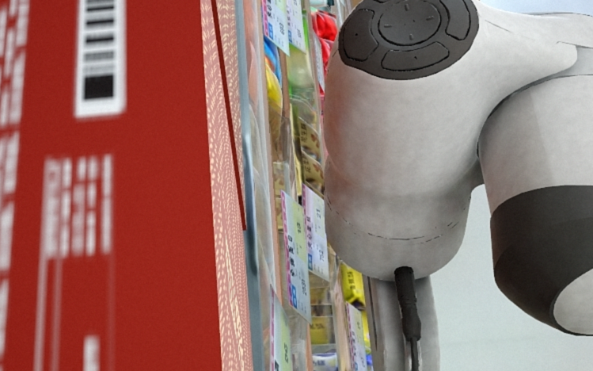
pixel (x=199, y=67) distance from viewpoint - 0.37 m
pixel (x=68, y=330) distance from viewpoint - 0.31 m
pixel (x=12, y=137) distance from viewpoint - 0.36 m
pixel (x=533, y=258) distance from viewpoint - 0.54 m
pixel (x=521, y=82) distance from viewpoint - 0.59 m
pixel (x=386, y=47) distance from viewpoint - 0.56 m
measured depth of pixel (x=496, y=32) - 0.57 m
